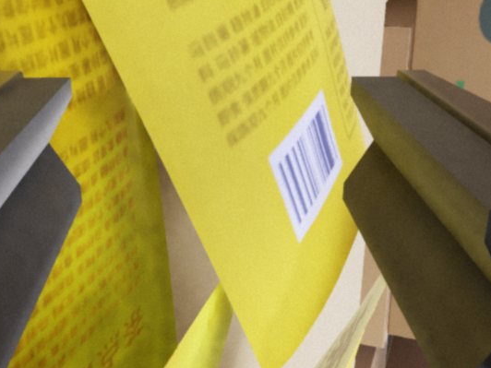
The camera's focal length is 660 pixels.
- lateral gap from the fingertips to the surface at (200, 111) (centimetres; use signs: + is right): -0.2
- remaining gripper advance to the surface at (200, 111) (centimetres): 2.8
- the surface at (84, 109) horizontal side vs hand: left
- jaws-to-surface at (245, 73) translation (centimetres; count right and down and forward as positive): [+0.8, -0.3, +4.1]
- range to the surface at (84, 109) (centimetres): 14.2
